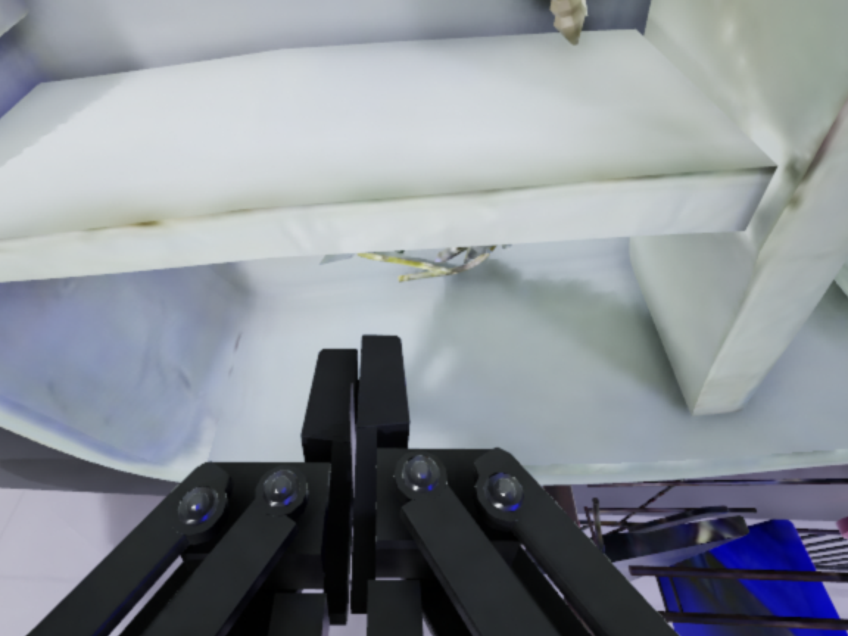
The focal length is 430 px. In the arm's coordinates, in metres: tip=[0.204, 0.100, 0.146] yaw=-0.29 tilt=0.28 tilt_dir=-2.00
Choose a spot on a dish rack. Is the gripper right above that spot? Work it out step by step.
Dish rack: pixel (753, 573)
Spot straight below the gripper: (373, 190)
Offset right in the image ≈ 0.147 m
Offset up in the image ≈ -0.121 m
Image right, in the arm's axes = (cos(yaw), sin(yaw)) = (cos(-0.29), sin(-0.29)) = (0.958, -0.286)
Image up, in the arm's axes = (-sin(yaw), cos(yaw)) = (0.286, 0.958)
Move = offset right × image right + offset up × image up = 0.147 × (0.958, -0.286) + (-0.121) × (0.286, 0.958) = (0.106, -0.158) m
Goal = tip + move = (0.204, 0.100) + (0.106, -0.158) = (0.310, -0.058) m
Length of the move = √(0.106² + (-0.158)²) = 0.190 m
Lined up (within 0.02 m)? 0.190 ≥ 0.02, so no
